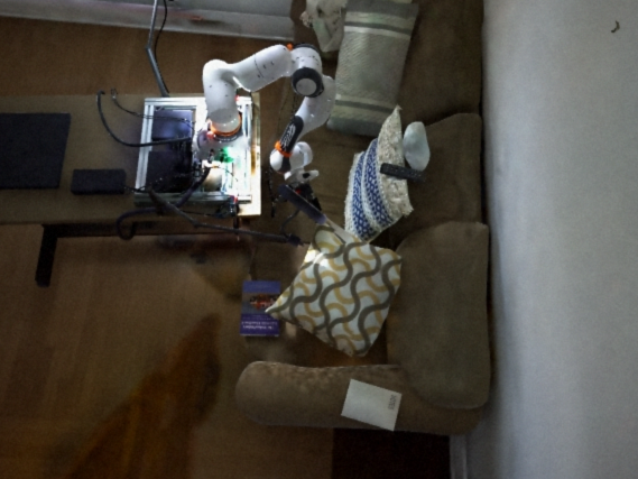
Input: Could you estimate how far the white notepad at (x=363, y=404) is from the camera in feet?
Output: 6.8 ft
Input: What's the distance to the black remote control at (x=391, y=172) from the camera position in feet?
Output: 7.6 ft
Input: Tell me by how much the grey striped pillow at (x=358, y=98) is farther from the camera than the point at (x=273, y=62). (Unit: feet)
Output: 2.5 ft
Input: In this picture, how far from the camera is the point at (x=11, y=123) in feet?
Output: 8.2 ft
Input: The point at (x=634, y=199): less than 2.4 ft from camera? True or false?
Output: false
